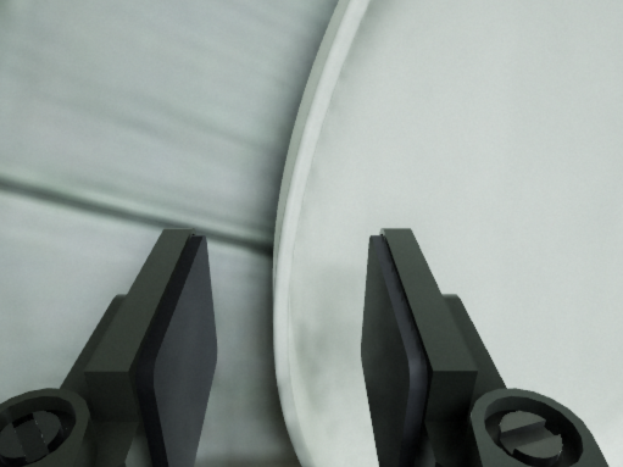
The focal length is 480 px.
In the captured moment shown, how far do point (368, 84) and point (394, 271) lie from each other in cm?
4.2

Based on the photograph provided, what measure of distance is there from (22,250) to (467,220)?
10.1 centimetres

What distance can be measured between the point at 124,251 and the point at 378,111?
0.059 metres

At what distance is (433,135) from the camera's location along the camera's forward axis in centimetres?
11.0

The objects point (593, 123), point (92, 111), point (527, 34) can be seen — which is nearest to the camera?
point (92, 111)

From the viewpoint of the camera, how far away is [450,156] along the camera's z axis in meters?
0.115

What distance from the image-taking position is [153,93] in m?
0.085

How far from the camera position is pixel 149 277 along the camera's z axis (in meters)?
0.071

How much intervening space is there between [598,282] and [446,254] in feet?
0.233

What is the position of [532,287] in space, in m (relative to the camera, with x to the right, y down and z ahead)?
(0.068, 0.017, 0.150)

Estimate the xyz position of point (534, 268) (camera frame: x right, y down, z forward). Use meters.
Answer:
(0.067, 0.011, 0.146)

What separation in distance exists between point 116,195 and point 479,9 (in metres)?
0.082

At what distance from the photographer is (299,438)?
0.334ft

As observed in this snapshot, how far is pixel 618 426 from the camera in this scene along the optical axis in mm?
211

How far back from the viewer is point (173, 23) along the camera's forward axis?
82 mm

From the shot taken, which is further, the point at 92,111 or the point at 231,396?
the point at 231,396

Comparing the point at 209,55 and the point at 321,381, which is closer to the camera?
the point at 209,55

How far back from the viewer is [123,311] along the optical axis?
63 millimetres

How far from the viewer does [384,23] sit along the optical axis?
0.095 meters

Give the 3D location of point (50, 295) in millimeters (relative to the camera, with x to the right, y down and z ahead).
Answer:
(-50, 12, 92)

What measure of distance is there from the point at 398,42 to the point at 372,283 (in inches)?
1.91

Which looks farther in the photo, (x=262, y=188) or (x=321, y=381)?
(x=321, y=381)

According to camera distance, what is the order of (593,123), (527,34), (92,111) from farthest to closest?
1. (593,123)
2. (527,34)
3. (92,111)
